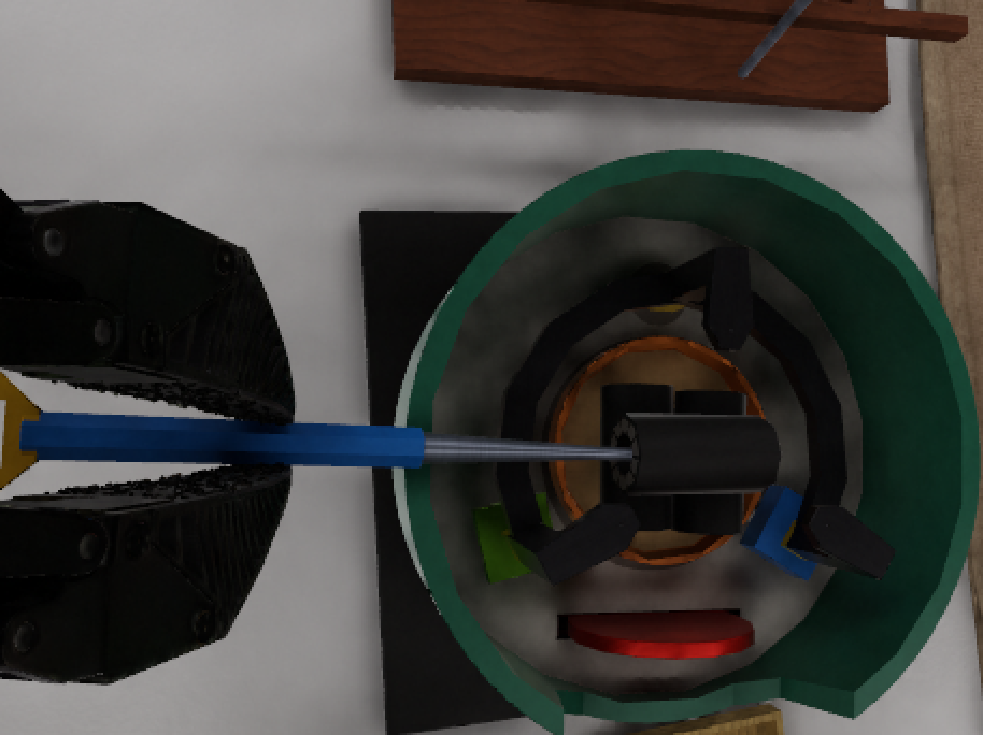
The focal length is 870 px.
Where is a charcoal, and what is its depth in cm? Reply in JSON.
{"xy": [654, 439], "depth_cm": 24.4}
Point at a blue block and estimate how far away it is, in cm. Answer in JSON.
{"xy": [775, 499], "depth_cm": 29.9}
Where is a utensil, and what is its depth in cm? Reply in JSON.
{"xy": [100, 437], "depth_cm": 18.1}
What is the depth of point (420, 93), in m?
0.334
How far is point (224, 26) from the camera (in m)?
0.316
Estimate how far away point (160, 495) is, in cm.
15.0
